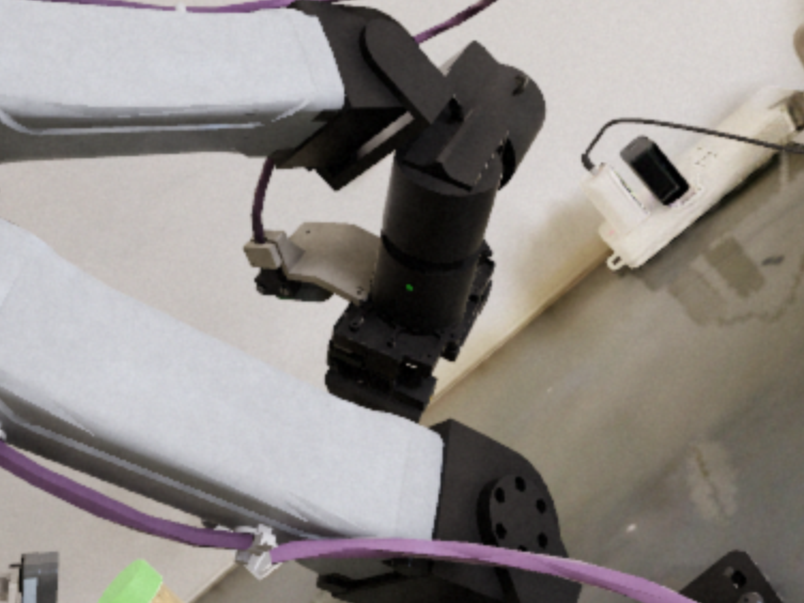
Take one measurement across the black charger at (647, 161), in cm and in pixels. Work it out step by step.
True size ≈ 6.6 cm
Edge pixels: (631, 141), (678, 198)
Size in the image = √((678 - 631)² + (198 - 141)²) = 74 px
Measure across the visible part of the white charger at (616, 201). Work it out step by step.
True size ≈ 5.8 cm
Edge pixels: (594, 175), (637, 226)
Size in the image = √((637 - 594)² + (226 - 175)²) = 67 px
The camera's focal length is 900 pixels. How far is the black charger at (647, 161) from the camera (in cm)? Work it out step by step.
Distance from the camera = focal length × true size / size in the image = 900 × 6.6 / 74 = 80.3 cm
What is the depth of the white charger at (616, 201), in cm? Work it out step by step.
Distance from the camera = focal length × true size / size in the image = 900 × 5.8 / 67 = 77.9 cm
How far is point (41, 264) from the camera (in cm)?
29.1
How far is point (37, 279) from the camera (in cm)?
28.8
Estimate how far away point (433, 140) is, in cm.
46.8
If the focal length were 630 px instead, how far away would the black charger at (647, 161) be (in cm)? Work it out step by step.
Distance from the camera = focal length × true size / size in the image = 630 × 6.6 / 74 = 56.2 cm
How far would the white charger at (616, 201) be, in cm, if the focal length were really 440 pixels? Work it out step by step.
Distance from the camera = focal length × true size / size in the image = 440 × 5.8 / 67 = 38.1 cm
